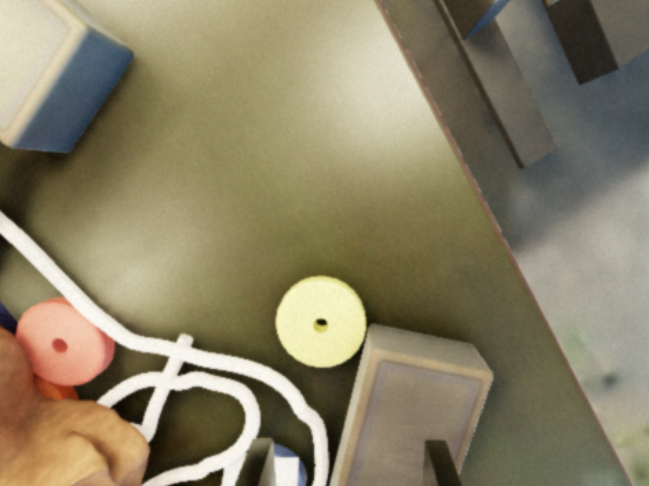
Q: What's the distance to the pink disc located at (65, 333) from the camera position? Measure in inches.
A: ~6.4 inches
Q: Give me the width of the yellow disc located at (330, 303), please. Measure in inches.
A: ~1.5 inches
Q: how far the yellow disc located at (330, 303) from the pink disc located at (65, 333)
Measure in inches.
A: ~4.5 inches
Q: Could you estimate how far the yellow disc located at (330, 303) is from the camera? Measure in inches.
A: ~6.2 inches
